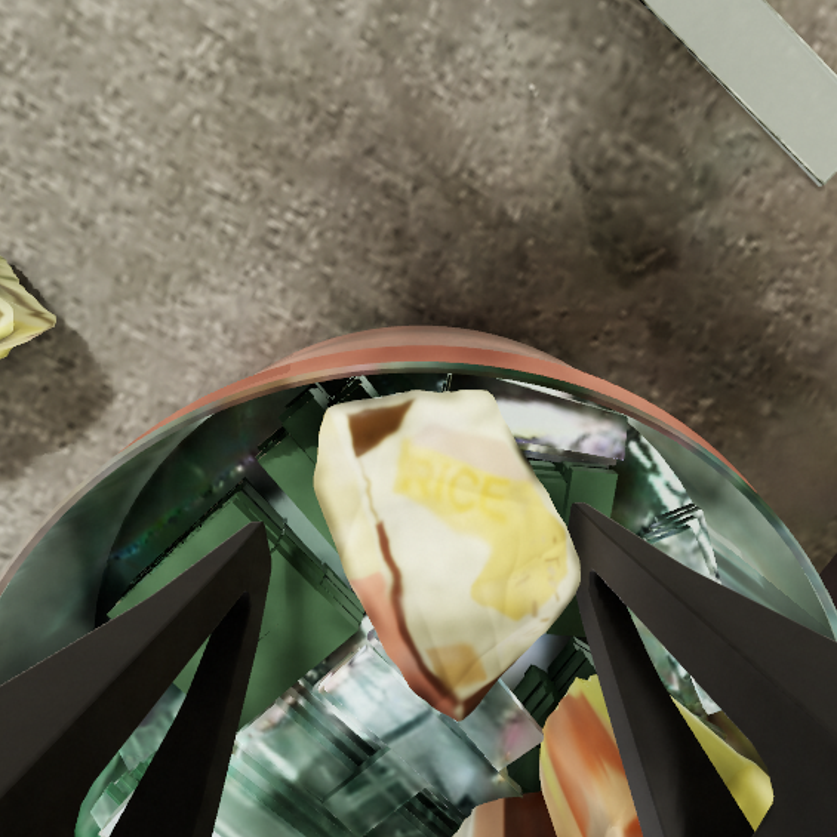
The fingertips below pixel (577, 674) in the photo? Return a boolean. False
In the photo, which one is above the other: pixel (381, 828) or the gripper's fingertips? The gripper's fingertips
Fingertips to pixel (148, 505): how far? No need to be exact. Roughly 10 centimetres
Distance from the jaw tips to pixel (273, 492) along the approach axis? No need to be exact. Roughly 4 centimetres
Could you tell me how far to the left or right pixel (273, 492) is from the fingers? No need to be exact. Left: 5 centimetres
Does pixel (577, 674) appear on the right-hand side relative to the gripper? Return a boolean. True
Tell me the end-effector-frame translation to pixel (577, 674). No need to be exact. Right: 5 centimetres / down: 6 centimetres / forward: 1 centimetre
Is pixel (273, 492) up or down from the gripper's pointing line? Down
